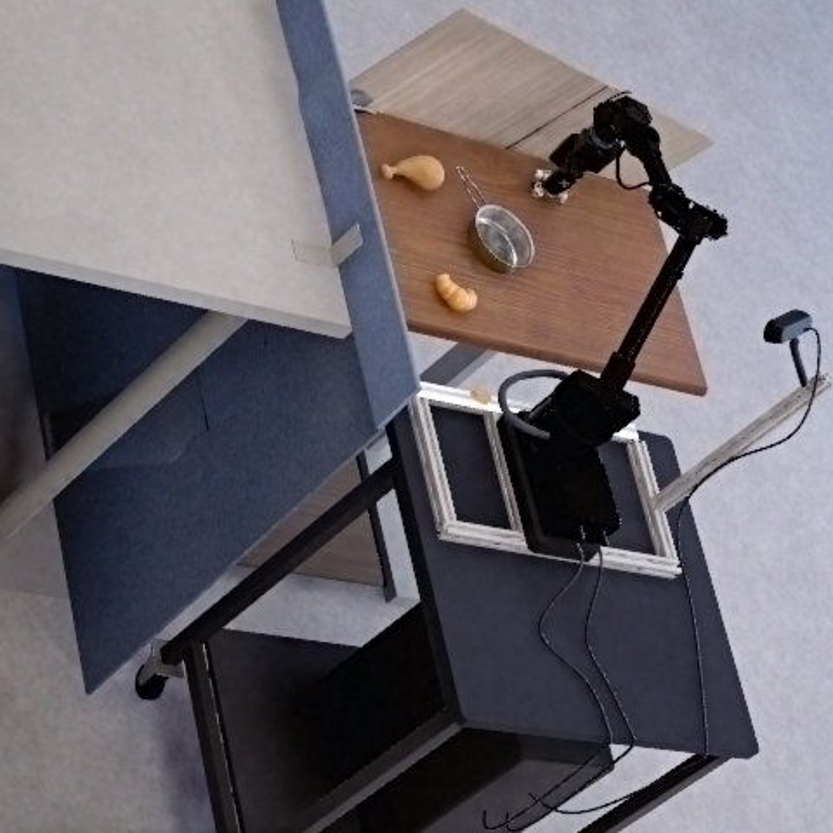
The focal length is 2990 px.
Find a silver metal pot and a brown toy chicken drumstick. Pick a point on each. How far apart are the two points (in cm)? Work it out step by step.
Silver metal pot: pixel (511, 242), depth ≈ 408.1 cm
Brown toy chicken drumstick: pixel (432, 176), depth ≈ 398.8 cm
Difference in the image plane ≈ 12.9 cm
Depth difference = 408.1 - 398.8 = 9.3 cm
Distance = √(difference in the image plane² + depth difference²) = √(12.9² + 9.3²) = 15.9 cm
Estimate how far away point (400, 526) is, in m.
4.679
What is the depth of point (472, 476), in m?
3.872
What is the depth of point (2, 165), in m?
3.478
